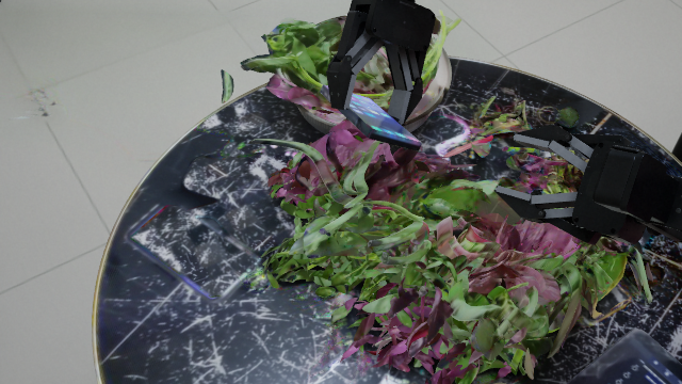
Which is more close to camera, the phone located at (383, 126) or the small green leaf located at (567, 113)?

the phone

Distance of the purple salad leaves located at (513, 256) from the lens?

roughly 906 mm

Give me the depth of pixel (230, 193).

roughly 1031 mm

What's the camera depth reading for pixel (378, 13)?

roughly 839 mm

